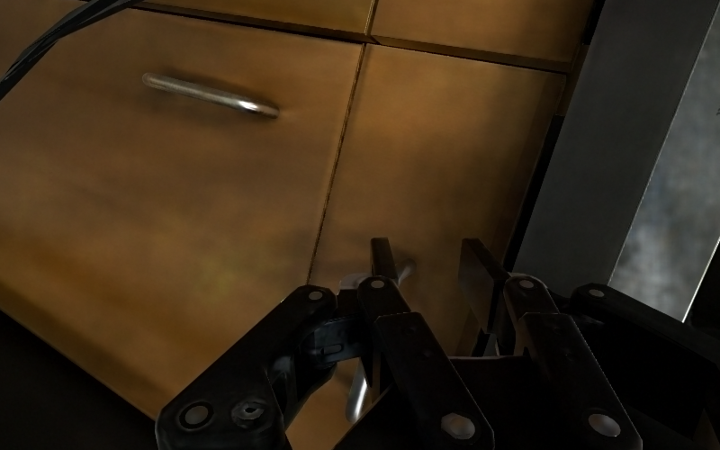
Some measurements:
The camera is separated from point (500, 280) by 132 millimetres.
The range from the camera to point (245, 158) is 298 millimetres.
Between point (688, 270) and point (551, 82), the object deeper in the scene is point (688, 270).
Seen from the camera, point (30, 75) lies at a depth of 403 millimetres.
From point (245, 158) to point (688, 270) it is 329 millimetres.
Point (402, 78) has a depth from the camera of 242 millimetres.
